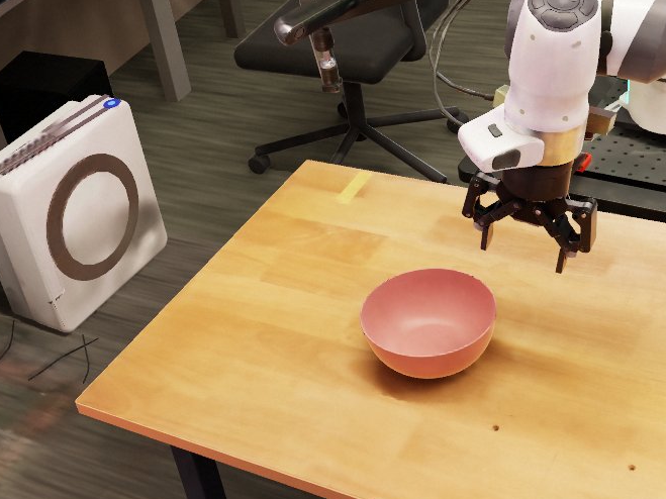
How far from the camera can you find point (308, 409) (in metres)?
1.43

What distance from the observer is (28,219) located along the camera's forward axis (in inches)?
102.81

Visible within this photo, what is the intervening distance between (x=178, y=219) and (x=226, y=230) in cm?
16.4

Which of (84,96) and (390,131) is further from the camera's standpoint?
(390,131)

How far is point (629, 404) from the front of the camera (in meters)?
1.36

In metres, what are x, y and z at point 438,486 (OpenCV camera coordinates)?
(0.117, 0.264, 1.306)

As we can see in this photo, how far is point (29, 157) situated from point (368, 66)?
81.3 cm

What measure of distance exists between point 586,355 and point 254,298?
0.46 m

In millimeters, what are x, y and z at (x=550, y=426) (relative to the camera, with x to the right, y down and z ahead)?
(250, 204, 1353)

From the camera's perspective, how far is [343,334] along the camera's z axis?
153.7 cm

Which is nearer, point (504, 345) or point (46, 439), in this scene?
point (504, 345)

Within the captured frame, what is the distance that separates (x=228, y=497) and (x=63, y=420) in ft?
1.58

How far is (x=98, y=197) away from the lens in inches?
109.85

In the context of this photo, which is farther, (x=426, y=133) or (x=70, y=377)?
(x=426, y=133)

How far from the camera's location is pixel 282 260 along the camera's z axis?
1.69 meters

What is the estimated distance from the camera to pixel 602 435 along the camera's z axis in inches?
52.39

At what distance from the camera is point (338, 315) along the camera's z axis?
1570 mm

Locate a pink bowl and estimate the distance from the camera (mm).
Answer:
(408, 314), 1529 mm
